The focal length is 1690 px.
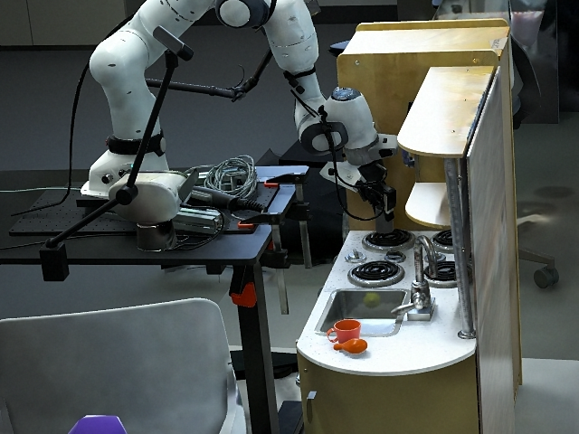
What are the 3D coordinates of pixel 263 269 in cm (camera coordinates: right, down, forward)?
(-8.4, 17.2, 548.0)

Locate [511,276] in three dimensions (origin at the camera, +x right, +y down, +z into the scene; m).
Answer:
(0.571, 0.152, 4.345)

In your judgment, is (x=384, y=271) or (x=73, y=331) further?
(x=384, y=271)

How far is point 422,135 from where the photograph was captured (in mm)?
3556

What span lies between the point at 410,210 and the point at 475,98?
321mm

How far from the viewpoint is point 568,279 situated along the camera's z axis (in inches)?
204.93

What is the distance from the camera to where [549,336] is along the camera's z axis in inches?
190.72

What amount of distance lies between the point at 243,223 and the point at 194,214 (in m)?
0.12

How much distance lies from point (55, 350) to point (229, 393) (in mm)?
374

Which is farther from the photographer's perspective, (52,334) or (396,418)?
(396,418)

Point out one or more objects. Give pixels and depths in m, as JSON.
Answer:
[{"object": "enabling switch", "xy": [232, 204], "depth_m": 3.950}, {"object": "orange cup", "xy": [352, 329], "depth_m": 3.635}, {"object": "faucet", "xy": [419, 263], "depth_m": 3.681}, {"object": "dark short cylinder", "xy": [150, 236], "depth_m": 3.812}, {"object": "coiled grey cable", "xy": [223, 166], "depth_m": 4.118}, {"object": "tap lever", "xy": [406, 307], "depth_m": 3.677}]

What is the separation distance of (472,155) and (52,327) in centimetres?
97.1

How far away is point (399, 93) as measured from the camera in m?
4.06

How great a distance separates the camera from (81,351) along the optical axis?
3084 millimetres

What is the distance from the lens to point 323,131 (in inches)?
153.61

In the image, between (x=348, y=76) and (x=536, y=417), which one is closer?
(x=348, y=76)

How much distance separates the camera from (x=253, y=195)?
404.9 centimetres

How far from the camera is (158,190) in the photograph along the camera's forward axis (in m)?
3.77
